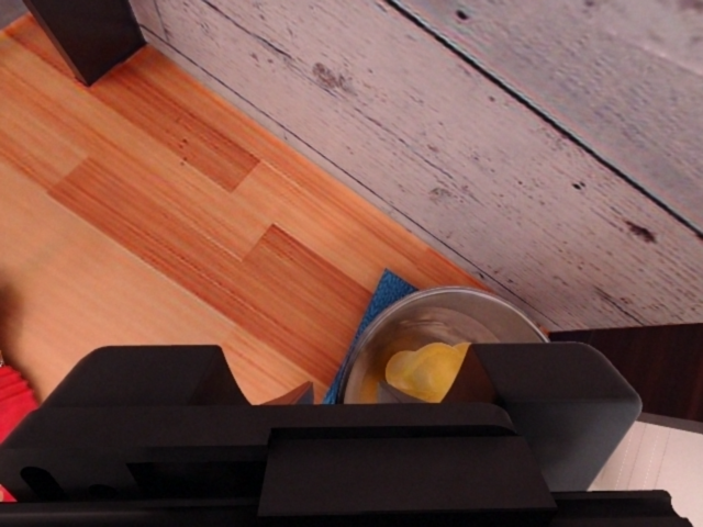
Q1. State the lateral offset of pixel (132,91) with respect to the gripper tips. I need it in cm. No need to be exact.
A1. That's 13 cm left.

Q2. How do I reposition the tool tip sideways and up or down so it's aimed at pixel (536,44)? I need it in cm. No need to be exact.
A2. Just 6 cm right and 13 cm up.

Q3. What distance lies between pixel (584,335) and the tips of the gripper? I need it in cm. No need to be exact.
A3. 15 cm from the fingertips.

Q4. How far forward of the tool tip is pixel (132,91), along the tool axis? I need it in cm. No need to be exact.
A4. About 13 cm along the axis.

